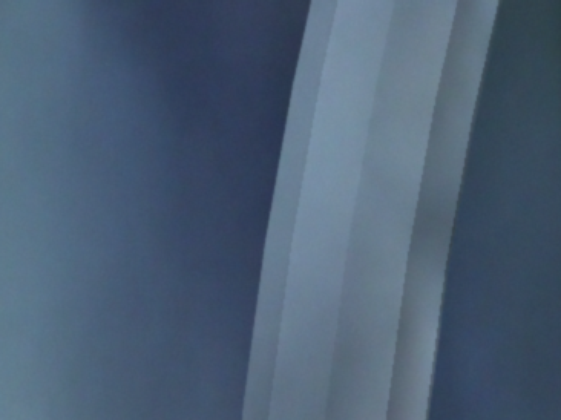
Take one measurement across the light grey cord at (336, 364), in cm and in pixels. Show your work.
True span: about 1.2 cm
Edges: (250, 353), (433, 377)
Apparent span = sqrt((433 - 250)^2 + (377 - 353)^2) = 185 px
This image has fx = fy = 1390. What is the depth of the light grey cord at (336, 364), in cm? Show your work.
Distance from the camera = focal length * true span / apparent span = 1390 * 1.2 / 185 = 9.0 cm
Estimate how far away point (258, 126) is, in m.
0.151
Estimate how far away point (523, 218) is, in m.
0.142
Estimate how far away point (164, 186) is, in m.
0.153
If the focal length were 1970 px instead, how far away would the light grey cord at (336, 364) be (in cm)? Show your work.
Distance from the camera = focal length * true span / apparent span = 1970 * 1.2 / 185 = 12.8 cm
